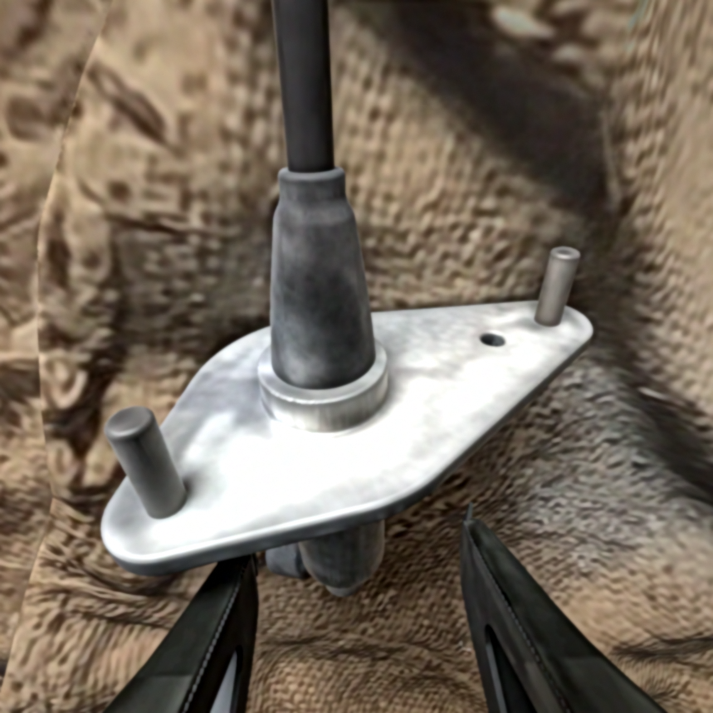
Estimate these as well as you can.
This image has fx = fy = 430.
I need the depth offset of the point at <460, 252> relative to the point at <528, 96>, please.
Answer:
My estimate is 2.5 cm.
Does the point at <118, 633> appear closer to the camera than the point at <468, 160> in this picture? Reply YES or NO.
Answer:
NO
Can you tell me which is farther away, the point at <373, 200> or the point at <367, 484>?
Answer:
The point at <373, 200> is the farther one.
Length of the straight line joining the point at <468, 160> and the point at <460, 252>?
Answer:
Around 2.1 cm, point to point.
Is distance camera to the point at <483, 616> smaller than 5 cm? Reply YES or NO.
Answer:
NO
